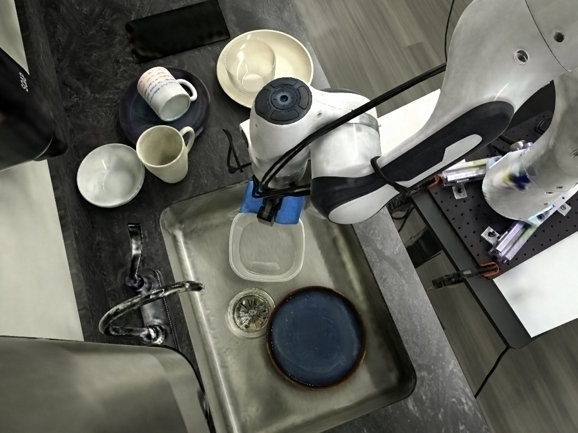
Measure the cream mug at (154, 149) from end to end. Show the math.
Physical size ≈ 9.9 cm
Opposite edges: (136, 145), (187, 156)
Apparent size = √((187 − 136)² + (156 − 145)²) = 52 px
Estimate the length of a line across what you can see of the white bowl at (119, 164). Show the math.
Physical size ≈ 13.8 cm
Opposite edges: (76, 175), (144, 175)
Apparent size = 144 − 76 = 68 px
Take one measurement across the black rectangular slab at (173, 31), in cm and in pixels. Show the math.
Physical size ≈ 24.3 cm
Opposite edges: (129, 43), (224, 18)
Apparent size = √((224 − 129)² + (43 − 18)²) = 98 px
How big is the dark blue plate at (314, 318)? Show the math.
Physical size ≈ 22.5 cm
Opposite edges: (316, 285), (316, 391)
Apparent size = 391 − 285 = 106 px
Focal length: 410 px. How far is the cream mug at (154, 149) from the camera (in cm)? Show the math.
Depth = focal length × physical size / apparent size = 410 × 9.9 / 52 = 78.1 cm
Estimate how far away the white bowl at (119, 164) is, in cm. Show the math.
Depth = focal length × physical size / apparent size = 410 × 13.8 / 68 = 83.2 cm
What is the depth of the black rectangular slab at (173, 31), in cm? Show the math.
Depth = focal length × physical size / apparent size = 410 × 24.3 / 98 = 101.7 cm
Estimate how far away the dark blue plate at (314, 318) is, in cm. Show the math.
Depth = focal length × physical size / apparent size = 410 × 22.5 / 106 = 87.0 cm
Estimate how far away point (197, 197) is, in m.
0.905
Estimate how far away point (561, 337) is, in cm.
163.2
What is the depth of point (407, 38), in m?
2.094
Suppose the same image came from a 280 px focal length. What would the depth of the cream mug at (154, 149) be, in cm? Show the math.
Depth = focal length × physical size / apparent size = 280 × 9.9 / 52 = 53.3 cm
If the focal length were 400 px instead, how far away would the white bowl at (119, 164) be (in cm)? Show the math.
Depth = focal length × physical size / apparent size = 400 × 13.8 / 68 = 81.2 cm
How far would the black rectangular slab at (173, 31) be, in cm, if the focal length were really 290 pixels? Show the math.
Depth = focal length × physical size / apparent size = 290 × 24.3 / 98 = 71.9 cm
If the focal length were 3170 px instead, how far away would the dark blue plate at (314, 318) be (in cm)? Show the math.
Depth = focal length × physical size / apparent size = 3170 × 22.5 / 106 = 672.9 cm
